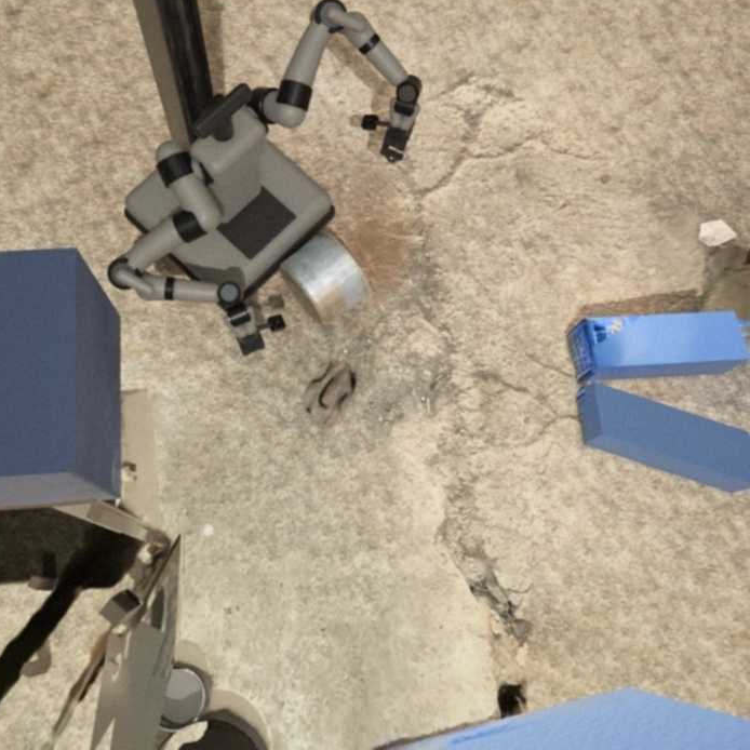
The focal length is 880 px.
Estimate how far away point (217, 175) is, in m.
2.286
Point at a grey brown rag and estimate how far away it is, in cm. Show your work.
Location: (324, 401)
Edges: (312, 416), (349, 364)
Size in pixels = √((349 - 312)² + (416 - 364)²) = 64 px
Real size ≈ 20.2 cm
Depth = focal length · real size / size in pixels = 880 · 20.2 / 64 = 277.8 cm
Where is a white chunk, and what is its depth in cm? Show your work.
Location: (715, 230)
Edges: (699, 237), (731, 229)
Size in pixels = √((731 - 699)² + (237 - 229)²) = 33 px
Real size ≈ 11.1 cm
Depth = focal length · real size / size in pixels = 880 · 11.1 / 33 = 296.0 cm
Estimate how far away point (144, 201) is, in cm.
269.0
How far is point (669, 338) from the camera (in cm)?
263.7
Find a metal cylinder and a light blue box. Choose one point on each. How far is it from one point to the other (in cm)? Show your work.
Metal cylinder: pixel (325, 295), depth ≈ 259.8 cm
Light blue box: pixel (591, 348), depth ≈ 262.0 cm
Gap in the image plane ≈ 80.6 cm
Depth gap = 262.0 - 259.8 = 2.2 cm
Total distance = √(gap in the image plane² + depth gap²) = √(80.6² + 2.2²) = 80.6 cm
